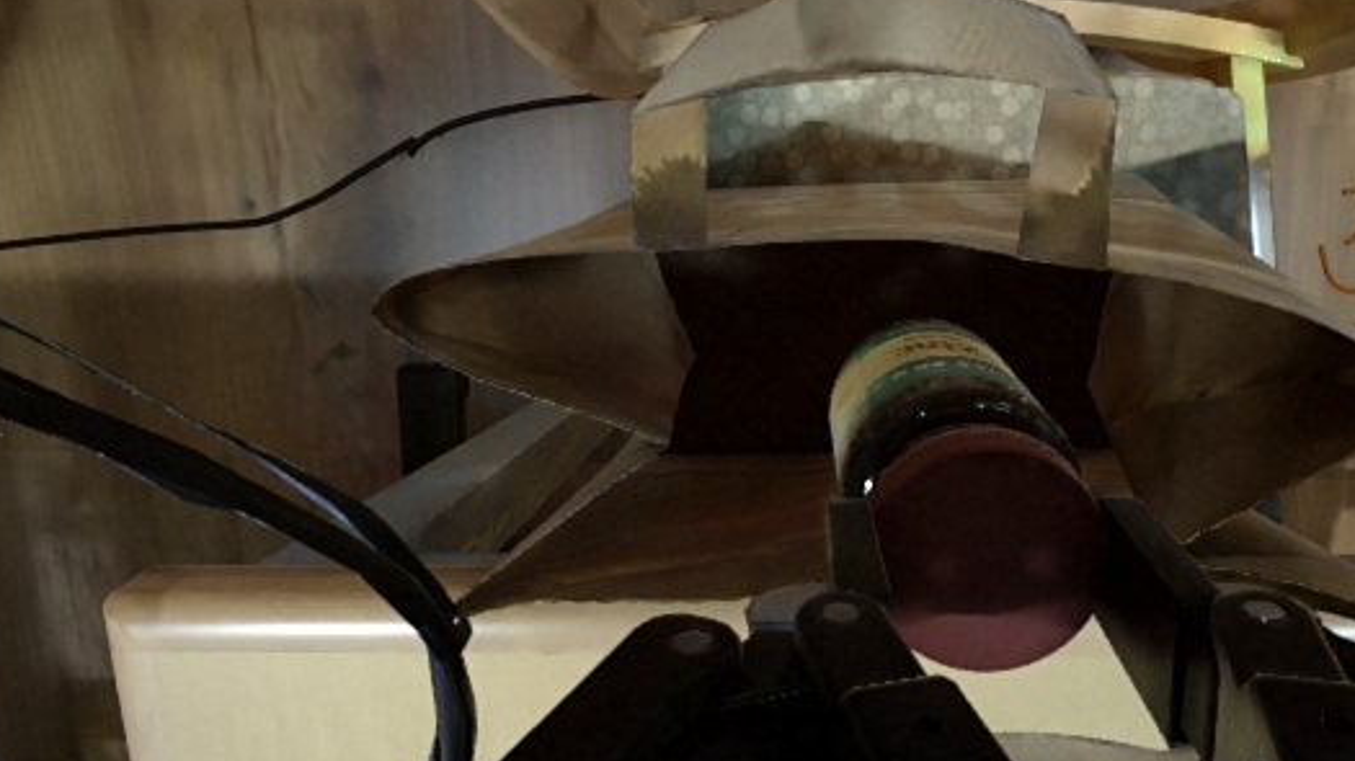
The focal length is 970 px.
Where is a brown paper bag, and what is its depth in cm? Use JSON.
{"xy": [643, 292], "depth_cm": 48.7}
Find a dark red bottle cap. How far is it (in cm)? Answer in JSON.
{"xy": [1005, 573], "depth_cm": 15.9}
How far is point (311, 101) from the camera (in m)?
1.070
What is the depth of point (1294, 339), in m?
0.327
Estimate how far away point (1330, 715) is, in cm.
9.3
